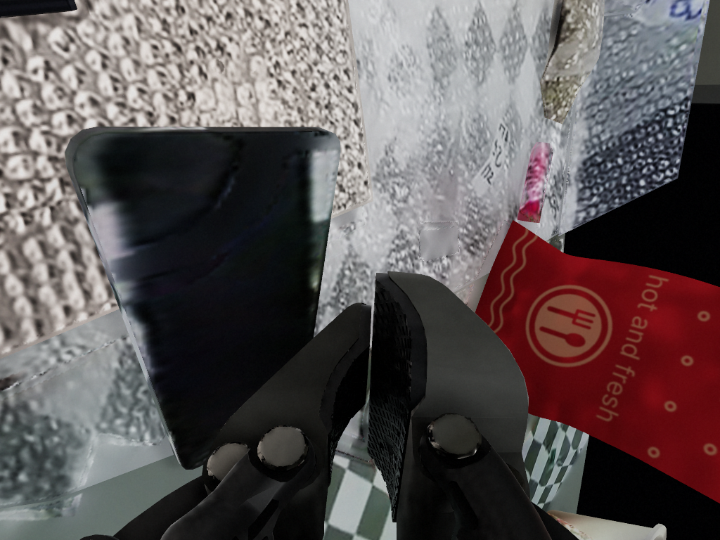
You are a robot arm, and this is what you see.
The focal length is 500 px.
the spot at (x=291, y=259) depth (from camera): 19.3 centimetres
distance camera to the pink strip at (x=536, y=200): 35.0 centimetres
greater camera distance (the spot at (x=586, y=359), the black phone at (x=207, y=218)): The spot at (x=586, y=359)
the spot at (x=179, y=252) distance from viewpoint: 15.5 centimetres
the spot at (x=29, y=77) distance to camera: 12.6 centimetres
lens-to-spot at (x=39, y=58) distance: 12.7 centimetres
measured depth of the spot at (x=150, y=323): 15.9 centimetres
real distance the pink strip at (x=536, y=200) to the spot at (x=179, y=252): 26.8 centimetres
